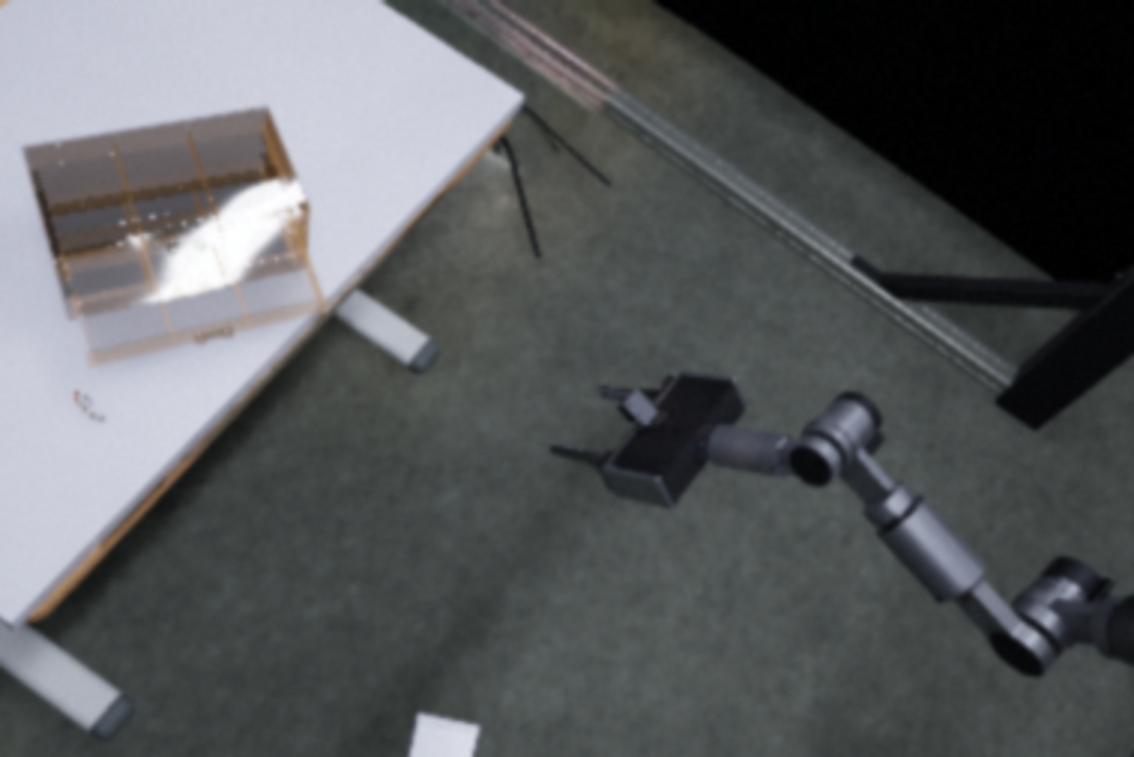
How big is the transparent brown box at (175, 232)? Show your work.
Actual span ≈ 23.5 cm
Endpoints: (51, 258), (307, 205)
Span in pixels = √((307 − 51)² + (258 − 205)²) = 261 px
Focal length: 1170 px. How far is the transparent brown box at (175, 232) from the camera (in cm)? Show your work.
Depth = focal length × actual span ÷ span in pixels = 1170 × 23.5 ÷ 261 = 105.3 cm
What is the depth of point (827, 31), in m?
2.023
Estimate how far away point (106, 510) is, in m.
1.056
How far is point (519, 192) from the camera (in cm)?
206.2
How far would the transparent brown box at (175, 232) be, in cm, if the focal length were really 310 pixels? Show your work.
Depth = focal length × actual span ÷ span in pixels = 310 × 23.5 ÷ 261 = 27.9 cm
